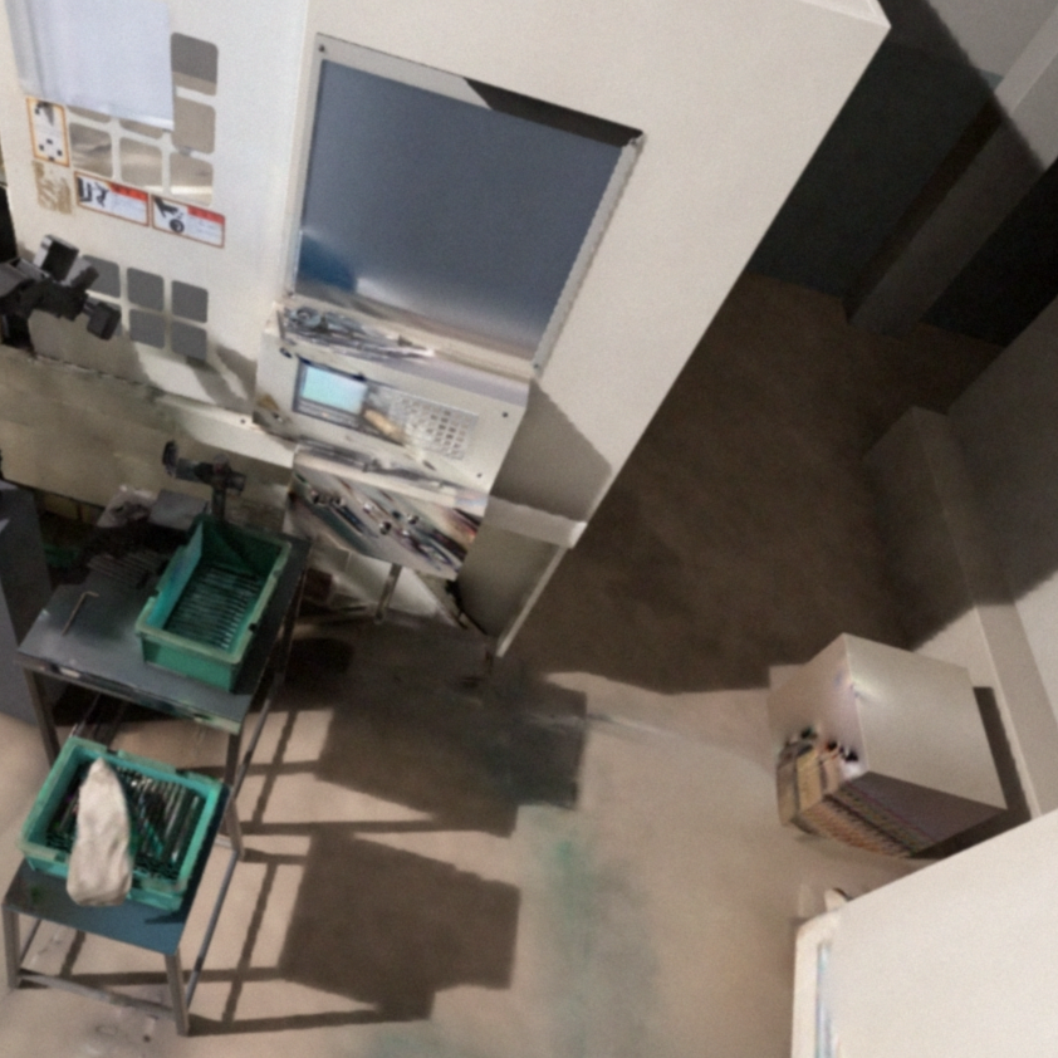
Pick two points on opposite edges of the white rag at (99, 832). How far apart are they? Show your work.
Real size ≈ 10.8 cm
Opposite edges: (75, 829), (138, 837)
Apparent size = √((138 − 75)² + (837 − 829)²) = 64 px
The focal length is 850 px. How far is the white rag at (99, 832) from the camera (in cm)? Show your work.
Depth = focal length × real size / apparent size = 850 × 10.8 / 64 = 143.4 cm
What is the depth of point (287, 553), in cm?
174.1
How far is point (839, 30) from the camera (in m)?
1.156
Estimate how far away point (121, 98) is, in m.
1.452
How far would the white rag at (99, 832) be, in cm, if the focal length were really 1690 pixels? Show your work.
Depth = focal length × real size / apparent size = 1690 × 10.8 / 64 = 285.2 cm
